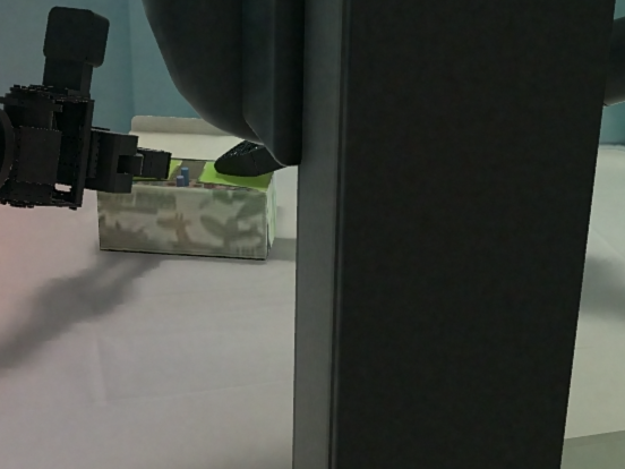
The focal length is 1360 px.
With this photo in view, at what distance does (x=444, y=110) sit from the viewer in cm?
69.6

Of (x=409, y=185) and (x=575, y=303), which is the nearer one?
(x=409, y=185)

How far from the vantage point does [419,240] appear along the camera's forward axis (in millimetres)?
721

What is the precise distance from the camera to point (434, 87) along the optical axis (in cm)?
68.9

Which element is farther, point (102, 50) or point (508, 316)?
point (102, 50)

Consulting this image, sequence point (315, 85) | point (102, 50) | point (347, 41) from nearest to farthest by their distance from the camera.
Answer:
1. point (347, 41)
2. point (315, 85)
3. point (102, 50)

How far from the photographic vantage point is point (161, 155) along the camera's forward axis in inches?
52.13

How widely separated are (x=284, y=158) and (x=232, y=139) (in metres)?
0.725

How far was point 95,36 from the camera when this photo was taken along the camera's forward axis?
118.3 centimetres

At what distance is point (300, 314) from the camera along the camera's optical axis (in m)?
0.796

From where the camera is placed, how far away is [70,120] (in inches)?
47.60

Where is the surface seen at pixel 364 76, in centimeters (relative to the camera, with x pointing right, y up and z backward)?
(2.6, 7.8, -67.5)

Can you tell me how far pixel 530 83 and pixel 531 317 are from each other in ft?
0.453

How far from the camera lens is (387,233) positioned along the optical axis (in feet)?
2.343

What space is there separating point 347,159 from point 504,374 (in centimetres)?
16.9

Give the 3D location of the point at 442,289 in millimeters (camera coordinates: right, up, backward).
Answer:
(71, -30, -737)

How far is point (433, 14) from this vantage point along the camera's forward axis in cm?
67.3

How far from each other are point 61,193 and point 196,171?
0.787ft

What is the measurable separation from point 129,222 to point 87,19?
0.263 m

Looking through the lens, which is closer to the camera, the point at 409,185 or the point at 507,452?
the point at 409,185

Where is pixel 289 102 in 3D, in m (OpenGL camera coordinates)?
(-0.013, 0.072, -0.746)

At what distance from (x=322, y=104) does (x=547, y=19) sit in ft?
0.403

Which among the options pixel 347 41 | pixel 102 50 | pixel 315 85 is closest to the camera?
pixel 347 41
